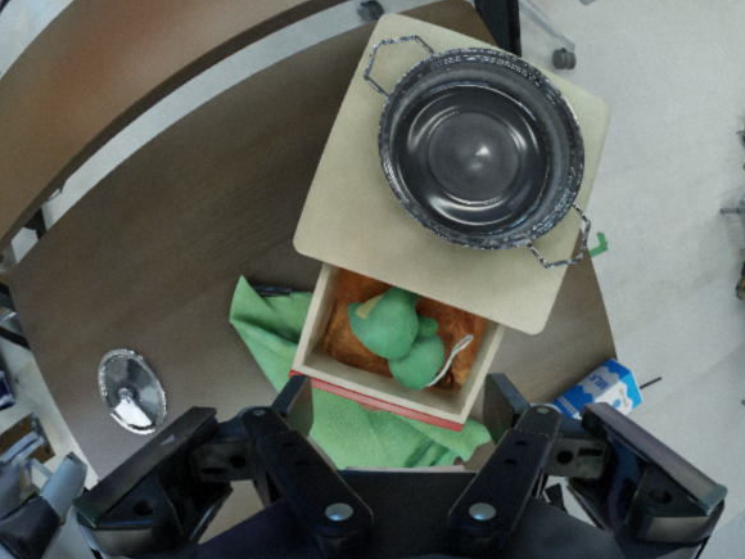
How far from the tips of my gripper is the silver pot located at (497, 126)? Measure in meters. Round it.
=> Measured from the fingertips, the silver pot located at (497, 126) is 0.15 m away.
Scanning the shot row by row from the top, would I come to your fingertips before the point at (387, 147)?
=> No.
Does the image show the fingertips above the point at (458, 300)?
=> No.
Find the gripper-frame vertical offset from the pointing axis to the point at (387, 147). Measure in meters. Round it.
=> The up/down move of the end effector in its own frame that lines it up with the point at (387, 147) is 0.11 m up.
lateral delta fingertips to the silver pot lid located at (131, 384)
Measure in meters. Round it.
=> Taken left-right from the claw, the silver pot lid located at (131, 384) is located 0.27 m to the left.
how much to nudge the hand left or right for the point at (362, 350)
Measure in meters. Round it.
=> To be in line with the point at (362, 350), the fingertips should slide 0.02 m to the left.
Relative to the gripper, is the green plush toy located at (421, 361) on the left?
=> No
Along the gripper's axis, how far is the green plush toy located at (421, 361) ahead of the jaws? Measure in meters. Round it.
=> Along the gripper's pointing direction, the green plush toy located at (421, 361) lies ahead of the fingertips by 0.06 m.
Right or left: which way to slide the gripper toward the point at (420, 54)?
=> From the hand's current position, the point at (420, 54) is to the right.
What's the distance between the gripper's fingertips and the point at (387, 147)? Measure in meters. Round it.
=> The point at (387, 147) lies roughly 0.11 m from the fingertips.
